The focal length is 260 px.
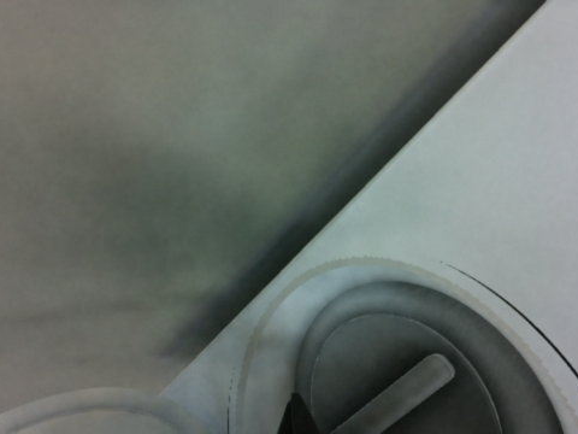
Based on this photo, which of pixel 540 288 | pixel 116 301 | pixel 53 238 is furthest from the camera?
pixel 116 301

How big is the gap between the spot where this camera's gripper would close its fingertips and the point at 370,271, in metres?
0.06

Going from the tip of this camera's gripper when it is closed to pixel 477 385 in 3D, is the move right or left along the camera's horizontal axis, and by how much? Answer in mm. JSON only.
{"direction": "right", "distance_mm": 59}

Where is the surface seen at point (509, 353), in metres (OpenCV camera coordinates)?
(0.075, 0.047, 0.089)

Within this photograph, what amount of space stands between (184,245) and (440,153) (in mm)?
109

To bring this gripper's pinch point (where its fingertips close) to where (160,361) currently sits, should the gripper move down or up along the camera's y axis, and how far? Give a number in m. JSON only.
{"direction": "down", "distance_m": 0.022}

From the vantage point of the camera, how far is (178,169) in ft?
0.30

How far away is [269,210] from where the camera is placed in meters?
0.13

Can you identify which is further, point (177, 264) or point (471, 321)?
point (177, 264)

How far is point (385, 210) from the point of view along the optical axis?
96mm

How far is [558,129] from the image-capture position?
7.5 centimetres

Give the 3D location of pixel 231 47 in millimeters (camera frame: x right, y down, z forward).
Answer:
(-18, -51, 77)

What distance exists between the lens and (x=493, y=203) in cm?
7.7

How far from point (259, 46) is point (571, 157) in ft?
0.31

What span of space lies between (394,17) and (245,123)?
0.07m

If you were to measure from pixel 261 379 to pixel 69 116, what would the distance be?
11.7cm

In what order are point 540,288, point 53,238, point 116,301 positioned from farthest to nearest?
point 116,301
point 53,238
point 540,288

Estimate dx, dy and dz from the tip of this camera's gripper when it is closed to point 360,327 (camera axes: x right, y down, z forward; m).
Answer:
(0.029, -0.023, 0.019)

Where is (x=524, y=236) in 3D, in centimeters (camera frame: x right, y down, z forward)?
(6.3, 0.5, 7.0)

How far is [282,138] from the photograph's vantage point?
10.5 centimetres

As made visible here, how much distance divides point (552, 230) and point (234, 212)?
0.348 ft

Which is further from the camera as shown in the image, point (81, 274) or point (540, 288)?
point (81, 274)

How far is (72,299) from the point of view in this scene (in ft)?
0.34

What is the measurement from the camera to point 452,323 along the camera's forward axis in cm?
10.1

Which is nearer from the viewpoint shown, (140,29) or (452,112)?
(140,29)

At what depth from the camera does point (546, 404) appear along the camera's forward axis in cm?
8.0
